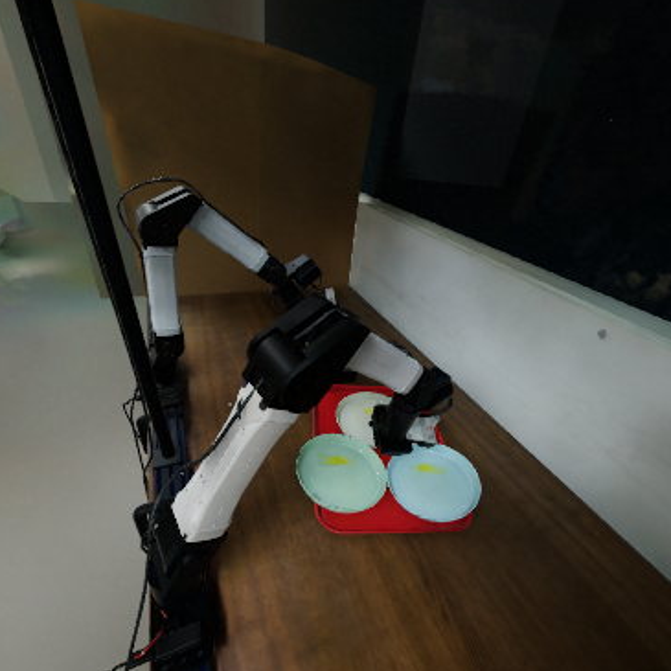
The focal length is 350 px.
Which one is farther, camera-wise: the red tray at column 399, row 521 or the surface at column 508, row 21?
The surface at column 508, row 21.

How much distance separates the camera from the light green plate at column 339, row 473 (inches)? Spell it out.
Twenty-seven inches.

Distance of the light blue plate at column 425, row 482 from the lens (inches)? Spell it out.
Twenty-seven inches.

Which of the surface at column 250, row 184 and the surface at column 664, row 260 is at the greater distance from the camera?
The surface at column 250, row 184.

The surface at column 219, row 633 nearer to the lens than the surface at column 655, row 342?
Yes.

How far is the surface at column 664, row 420 from where the picture was taken (inches)? Spell it out.
Twenty-two inches.

Need depth of the surface at column 609, row 208 from the camera. Use inches. Spell it out.
Twenty-six inches.

